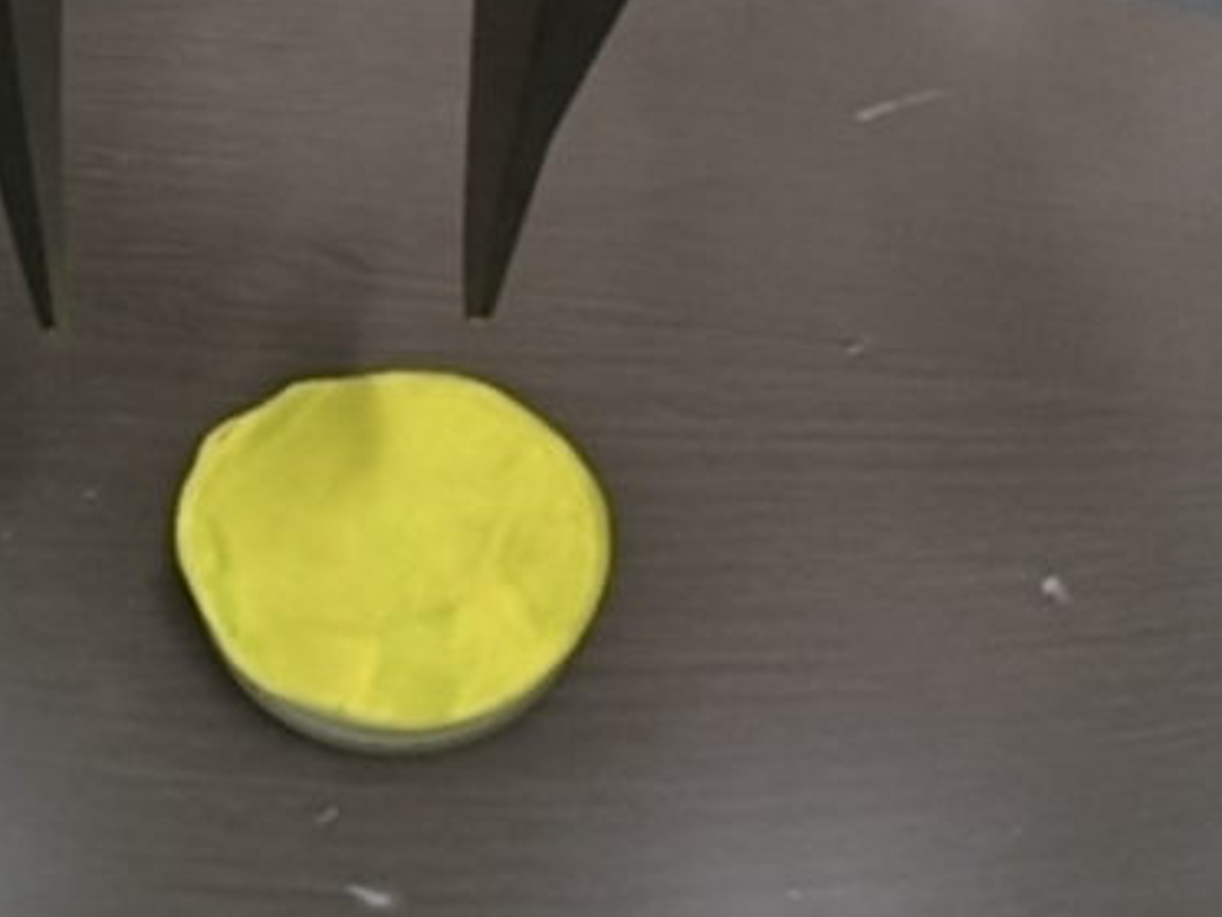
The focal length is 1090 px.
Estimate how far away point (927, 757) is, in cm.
23.0
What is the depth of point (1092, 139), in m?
0.42
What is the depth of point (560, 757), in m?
0.22
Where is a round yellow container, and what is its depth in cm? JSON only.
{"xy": [310, 520], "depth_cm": 22.6}
